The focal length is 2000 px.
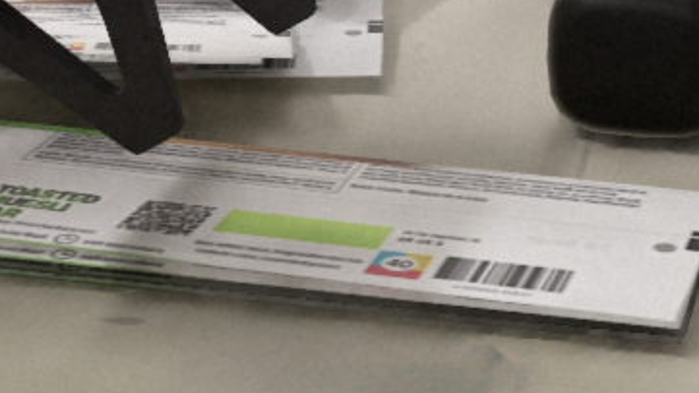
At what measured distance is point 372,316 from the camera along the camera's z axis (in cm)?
46.8

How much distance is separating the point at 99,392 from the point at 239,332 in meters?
0.041

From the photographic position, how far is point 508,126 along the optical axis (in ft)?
1.922

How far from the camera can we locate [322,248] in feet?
1.584

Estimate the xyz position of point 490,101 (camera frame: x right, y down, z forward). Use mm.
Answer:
(43, -29, 607)

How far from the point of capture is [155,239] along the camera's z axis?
19.31 inches

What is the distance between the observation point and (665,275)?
0.464 metres

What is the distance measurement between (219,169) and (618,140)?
119 mm

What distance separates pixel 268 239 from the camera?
489 mm

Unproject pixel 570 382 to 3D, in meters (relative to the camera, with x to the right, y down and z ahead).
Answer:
(0.048, 0.040, 0.435)

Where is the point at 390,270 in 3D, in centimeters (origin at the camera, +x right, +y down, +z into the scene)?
(1.0, 1.7, 47.0)

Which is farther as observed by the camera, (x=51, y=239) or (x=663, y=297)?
(x=51, y=239)

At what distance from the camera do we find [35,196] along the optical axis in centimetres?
51.8

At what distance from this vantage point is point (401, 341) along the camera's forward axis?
1.495ft

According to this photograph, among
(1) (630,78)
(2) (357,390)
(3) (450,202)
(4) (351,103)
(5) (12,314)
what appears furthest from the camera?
(4) (351,103)

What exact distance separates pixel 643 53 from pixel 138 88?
6.48 inches

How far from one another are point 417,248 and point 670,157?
0.361 ft

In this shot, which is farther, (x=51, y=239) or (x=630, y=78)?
(x=630, y=78)

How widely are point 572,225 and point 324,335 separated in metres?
0.074

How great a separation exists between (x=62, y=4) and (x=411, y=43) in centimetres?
12.2

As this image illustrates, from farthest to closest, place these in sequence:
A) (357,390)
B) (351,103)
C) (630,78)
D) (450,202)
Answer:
(351,103)
(630,78)
(450,202)
(357,390)

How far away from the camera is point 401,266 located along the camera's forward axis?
1.549ft

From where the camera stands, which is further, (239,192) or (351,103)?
(351,103)
